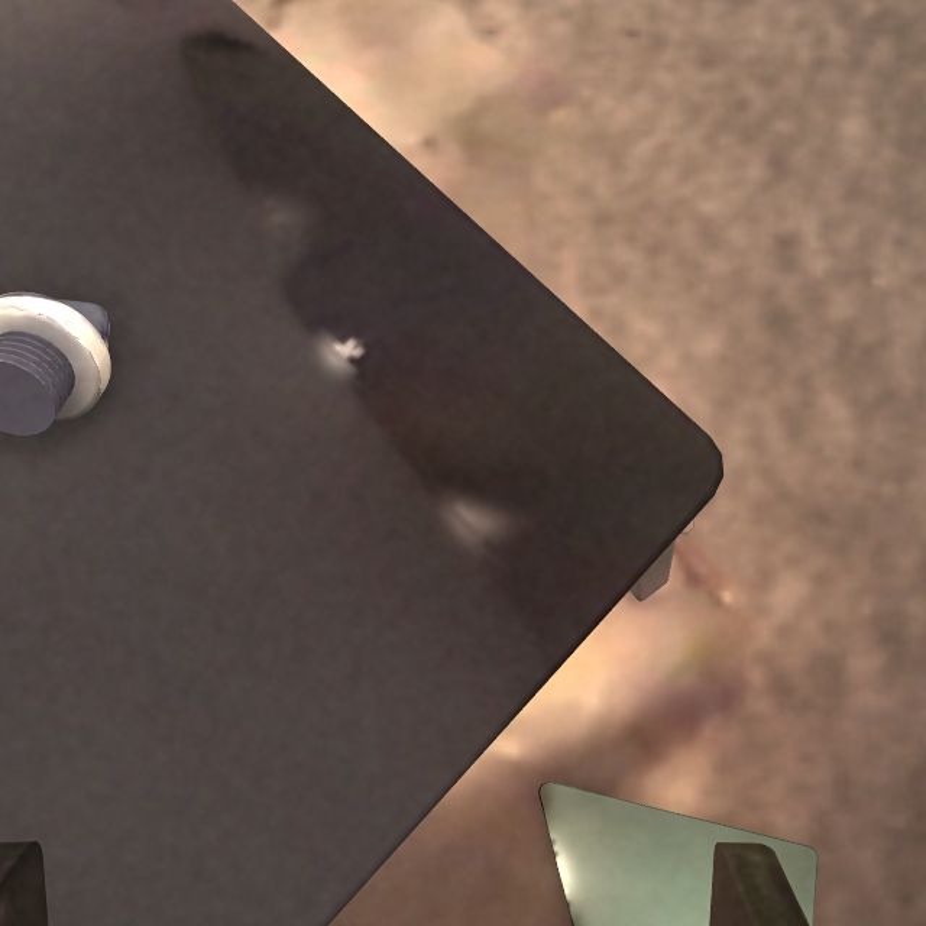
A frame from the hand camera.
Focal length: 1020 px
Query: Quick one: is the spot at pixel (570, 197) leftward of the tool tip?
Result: no
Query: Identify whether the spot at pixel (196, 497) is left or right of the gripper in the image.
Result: left
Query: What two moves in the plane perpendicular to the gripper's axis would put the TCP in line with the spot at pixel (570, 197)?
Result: right: 6.2 centimeters; up: 11.4 centimeters
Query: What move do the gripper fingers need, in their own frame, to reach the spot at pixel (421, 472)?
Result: right: 0.2 centimeters; up: 3.6 centimeters; forward: 9.2 centimeters
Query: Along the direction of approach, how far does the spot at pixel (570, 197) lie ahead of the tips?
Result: 35.7 centimeters
